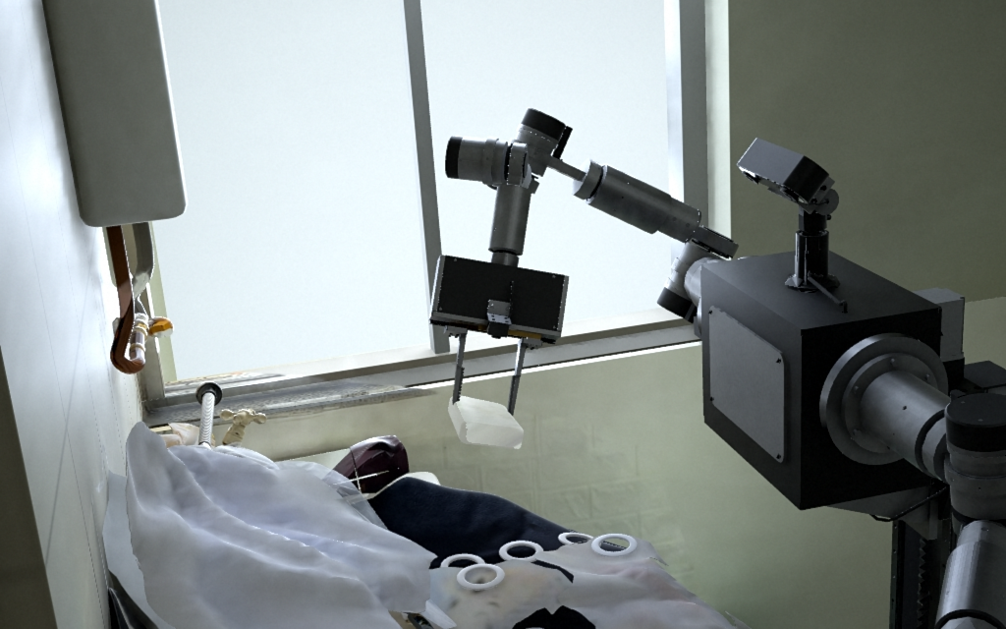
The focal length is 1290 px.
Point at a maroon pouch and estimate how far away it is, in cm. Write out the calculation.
Location: (389, 450)
Endpoints: (358, 443), (386, 485)
Apparent size = √((386 - 358)² + (485 - 443)²) = 50 px
Physical size ≈ 6.8 cm
Depth = focal length × physical size / apparent size = 1290 × 6.8 / 50 = 175.4 cm
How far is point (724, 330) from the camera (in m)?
1.668
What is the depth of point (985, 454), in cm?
125.6
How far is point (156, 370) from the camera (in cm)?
238.3
